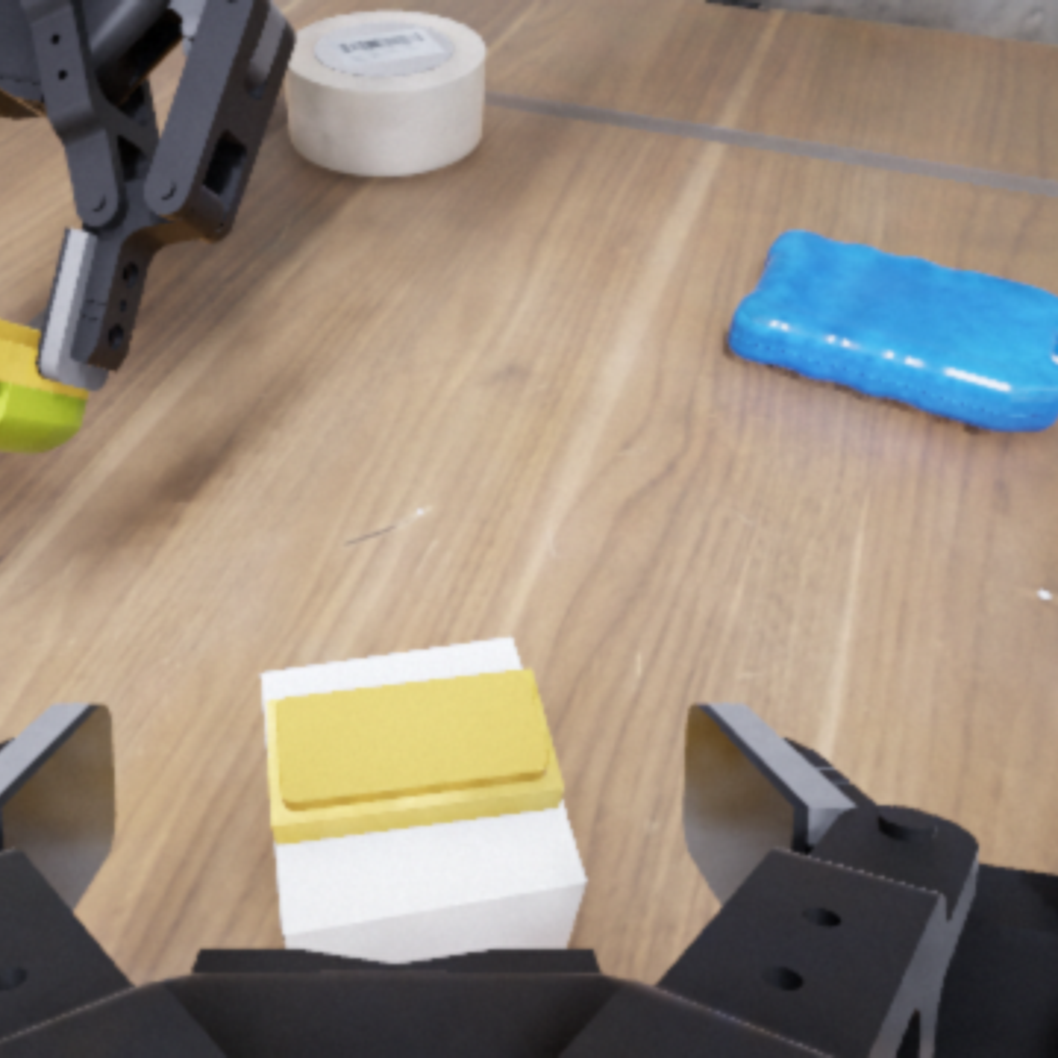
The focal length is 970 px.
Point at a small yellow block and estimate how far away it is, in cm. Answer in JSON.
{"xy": [477, 753], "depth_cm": 21.2}
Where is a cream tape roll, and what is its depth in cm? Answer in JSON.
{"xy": [409, 113], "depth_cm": 53.0}
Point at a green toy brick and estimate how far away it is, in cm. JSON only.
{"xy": [57, 415], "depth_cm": 25.5}
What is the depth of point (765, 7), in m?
0.734
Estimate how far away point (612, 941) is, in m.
0.263
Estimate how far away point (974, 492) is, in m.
0.378
